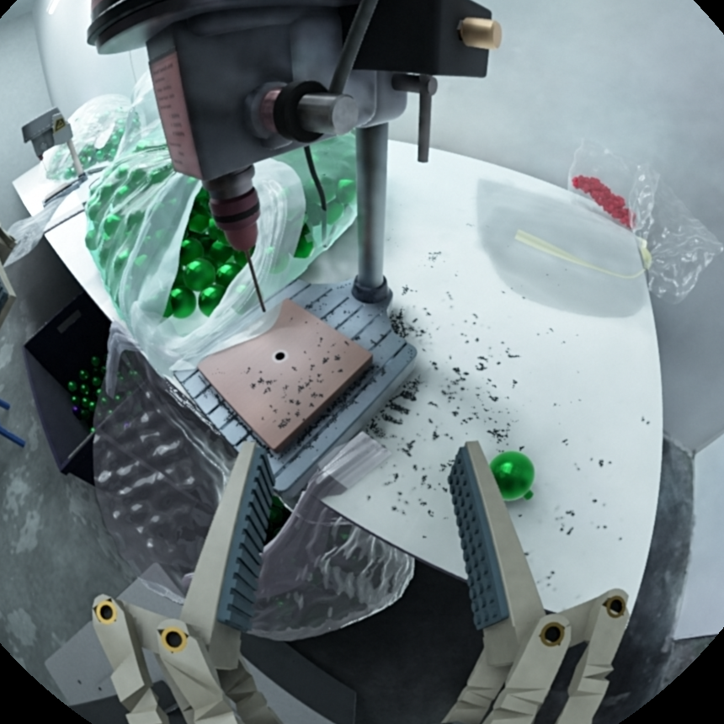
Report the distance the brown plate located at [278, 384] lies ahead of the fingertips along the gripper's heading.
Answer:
Still 4.9 inches.
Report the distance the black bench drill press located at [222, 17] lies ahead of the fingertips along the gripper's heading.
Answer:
Still 2.3 inches.
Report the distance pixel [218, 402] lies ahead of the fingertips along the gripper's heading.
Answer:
Still 4.6 inches.
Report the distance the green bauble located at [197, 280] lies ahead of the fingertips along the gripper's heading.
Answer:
Still 9.4 inches.
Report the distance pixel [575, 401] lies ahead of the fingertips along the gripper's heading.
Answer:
Still 4.8 inches.
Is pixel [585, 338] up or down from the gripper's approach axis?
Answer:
Move down.
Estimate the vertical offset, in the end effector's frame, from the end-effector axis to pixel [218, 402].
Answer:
Move the gripper 3.6 inches down.
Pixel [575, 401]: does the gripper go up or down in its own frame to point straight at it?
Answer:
Move the gripper down.
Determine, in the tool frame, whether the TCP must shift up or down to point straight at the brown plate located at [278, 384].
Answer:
You'd move down.
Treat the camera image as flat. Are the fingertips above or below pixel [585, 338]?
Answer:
In the camera image, the fingertips are below pixel [585, 338].
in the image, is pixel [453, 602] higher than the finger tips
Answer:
No.
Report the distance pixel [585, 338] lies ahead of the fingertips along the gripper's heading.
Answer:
Still 7.8 inches.
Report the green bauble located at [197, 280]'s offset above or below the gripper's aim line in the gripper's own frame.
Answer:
It's 1.3 inches down in the gripper's frame.
